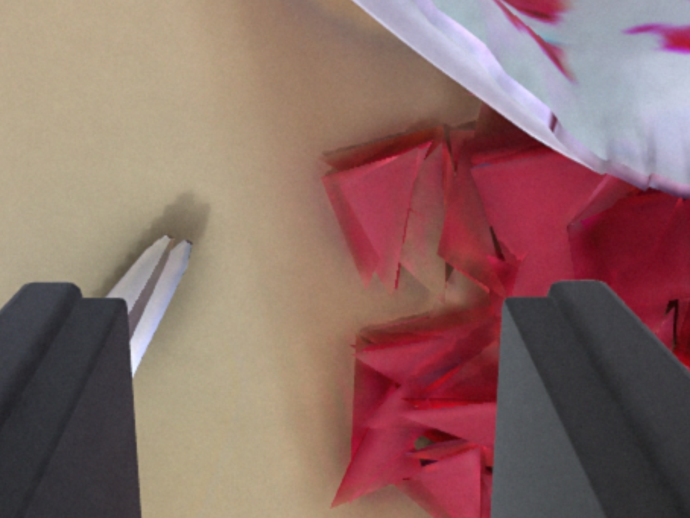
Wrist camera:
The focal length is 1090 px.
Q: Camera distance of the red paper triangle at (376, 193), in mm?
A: Its depth is about 167 mm.
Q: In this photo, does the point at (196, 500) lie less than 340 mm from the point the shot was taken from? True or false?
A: True.
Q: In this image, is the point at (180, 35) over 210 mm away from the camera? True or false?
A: False.
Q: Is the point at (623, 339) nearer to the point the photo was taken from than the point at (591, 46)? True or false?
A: True.
